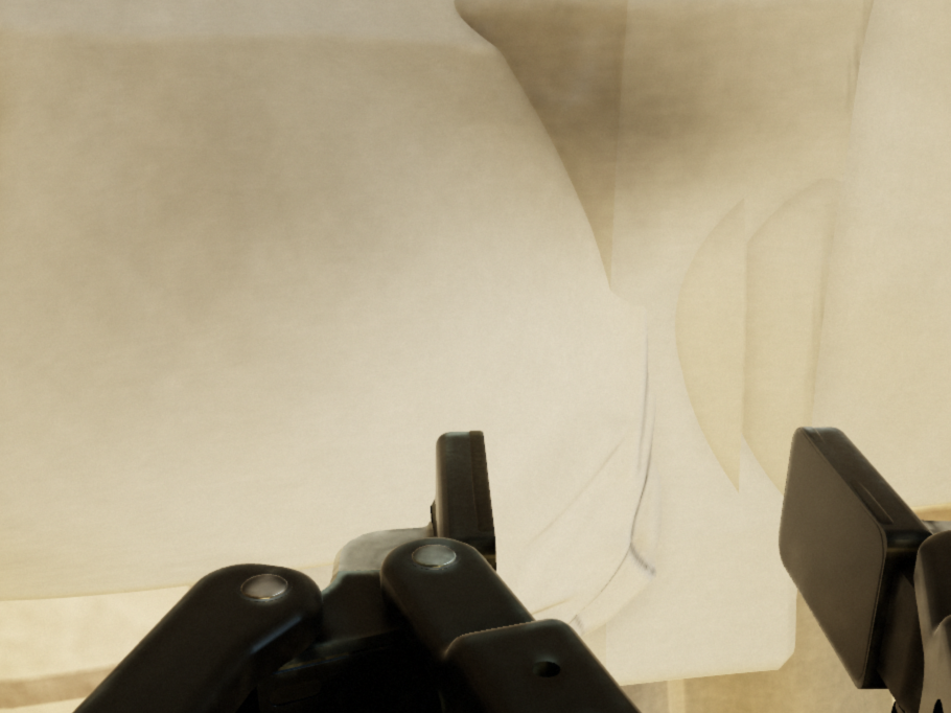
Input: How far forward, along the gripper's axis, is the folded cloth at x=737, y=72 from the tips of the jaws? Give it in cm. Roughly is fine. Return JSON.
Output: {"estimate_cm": 10}
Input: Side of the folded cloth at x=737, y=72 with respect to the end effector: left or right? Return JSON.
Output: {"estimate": "right"}
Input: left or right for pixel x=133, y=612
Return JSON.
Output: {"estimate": "left"}
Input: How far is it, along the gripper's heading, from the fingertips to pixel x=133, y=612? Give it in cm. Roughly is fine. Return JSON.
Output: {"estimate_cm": 12}
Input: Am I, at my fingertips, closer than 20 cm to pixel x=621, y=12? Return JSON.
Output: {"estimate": true}
